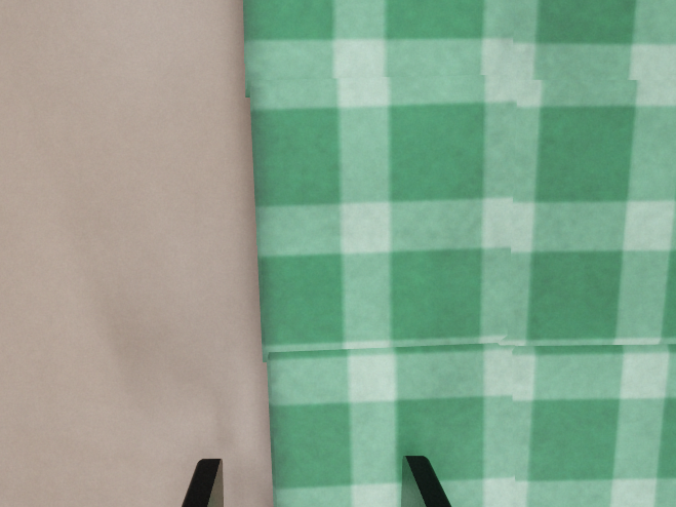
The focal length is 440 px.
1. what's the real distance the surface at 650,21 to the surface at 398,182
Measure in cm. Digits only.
7.9
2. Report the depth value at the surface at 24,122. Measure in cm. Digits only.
11.4
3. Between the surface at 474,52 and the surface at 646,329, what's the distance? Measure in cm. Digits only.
9.5
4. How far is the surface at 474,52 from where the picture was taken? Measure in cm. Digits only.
12.1
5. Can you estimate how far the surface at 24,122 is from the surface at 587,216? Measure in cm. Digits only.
16.1
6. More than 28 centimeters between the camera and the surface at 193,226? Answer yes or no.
No.
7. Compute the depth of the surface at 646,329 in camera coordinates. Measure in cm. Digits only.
13.9
